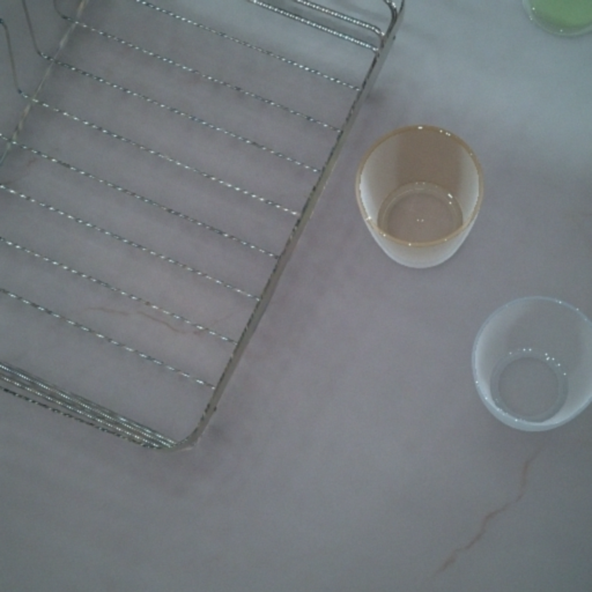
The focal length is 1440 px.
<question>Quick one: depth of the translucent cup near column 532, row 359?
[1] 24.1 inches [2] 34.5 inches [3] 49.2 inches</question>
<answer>[2]</answer>
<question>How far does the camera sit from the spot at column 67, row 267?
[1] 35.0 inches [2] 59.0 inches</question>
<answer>[1]</answer>
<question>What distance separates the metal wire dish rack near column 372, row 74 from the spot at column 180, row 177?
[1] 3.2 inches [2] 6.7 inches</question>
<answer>[2]</answer>
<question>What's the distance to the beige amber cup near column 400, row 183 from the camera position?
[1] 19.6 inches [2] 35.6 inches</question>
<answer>[2]</answer>
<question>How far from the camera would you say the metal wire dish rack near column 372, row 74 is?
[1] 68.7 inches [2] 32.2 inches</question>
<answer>[2]</answer>
